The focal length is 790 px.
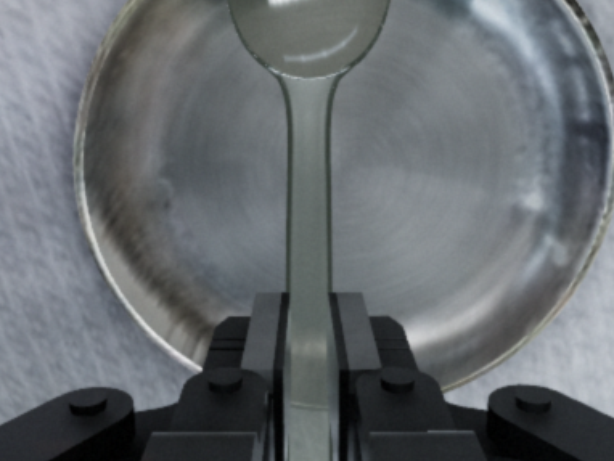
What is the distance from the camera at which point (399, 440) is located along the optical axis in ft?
0.29

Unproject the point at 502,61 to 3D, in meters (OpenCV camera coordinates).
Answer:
(0.050, -0.043, 0.201)

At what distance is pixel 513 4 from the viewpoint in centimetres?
19.1

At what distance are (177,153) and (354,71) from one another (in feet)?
0.17

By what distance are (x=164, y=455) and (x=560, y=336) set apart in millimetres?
174

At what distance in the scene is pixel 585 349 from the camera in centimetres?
23.8

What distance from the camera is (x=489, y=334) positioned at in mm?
225

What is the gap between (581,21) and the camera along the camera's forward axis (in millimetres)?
184

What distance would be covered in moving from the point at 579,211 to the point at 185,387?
0.14 metres

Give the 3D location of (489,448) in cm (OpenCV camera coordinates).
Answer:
(2.4, 2.9, 10.7)

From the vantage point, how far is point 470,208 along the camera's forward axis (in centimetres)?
21.8

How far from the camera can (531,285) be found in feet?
0.72

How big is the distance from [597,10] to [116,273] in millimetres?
142

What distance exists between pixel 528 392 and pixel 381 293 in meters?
0.12

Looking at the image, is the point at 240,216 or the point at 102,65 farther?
the point at 240,216

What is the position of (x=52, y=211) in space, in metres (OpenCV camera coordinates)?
(-0.070, -0.005, 0.218)

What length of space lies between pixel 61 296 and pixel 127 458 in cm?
13.3

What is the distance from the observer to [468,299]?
0.747 feet

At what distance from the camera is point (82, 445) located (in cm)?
10.0
